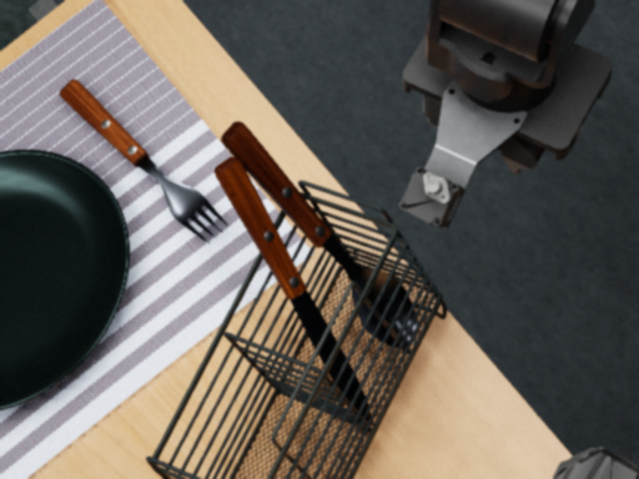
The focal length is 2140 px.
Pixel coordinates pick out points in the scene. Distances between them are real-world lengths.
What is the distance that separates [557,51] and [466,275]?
3.615ft

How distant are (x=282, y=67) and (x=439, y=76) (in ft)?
3.951

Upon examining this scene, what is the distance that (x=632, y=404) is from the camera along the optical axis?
2074 mm

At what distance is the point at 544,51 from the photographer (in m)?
1.112

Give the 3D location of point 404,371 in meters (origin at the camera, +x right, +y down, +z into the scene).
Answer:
(0.056, 0.086, 1.402)

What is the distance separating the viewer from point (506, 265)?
7.168ft

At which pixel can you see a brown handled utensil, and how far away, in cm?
(241, 137), 134.2 cm

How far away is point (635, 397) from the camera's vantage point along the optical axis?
2076 mm

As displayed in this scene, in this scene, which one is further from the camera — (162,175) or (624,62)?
(624,62)

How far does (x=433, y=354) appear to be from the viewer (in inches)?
56.59

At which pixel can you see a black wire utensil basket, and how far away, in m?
(358,420), 1.384 m

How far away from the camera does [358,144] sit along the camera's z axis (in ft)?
7.564

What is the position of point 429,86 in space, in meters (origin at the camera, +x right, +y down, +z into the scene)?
(0.061, -0.085, 1.184)

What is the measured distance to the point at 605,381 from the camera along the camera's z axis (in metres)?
2.094

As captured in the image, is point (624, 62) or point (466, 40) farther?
point (624, 62)

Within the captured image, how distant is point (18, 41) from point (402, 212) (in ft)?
2.219

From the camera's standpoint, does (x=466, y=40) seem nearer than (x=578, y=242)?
Yes

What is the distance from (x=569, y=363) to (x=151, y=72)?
674mm

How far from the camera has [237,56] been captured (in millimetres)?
2408

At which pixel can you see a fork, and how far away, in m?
[185,202], 1.548 m
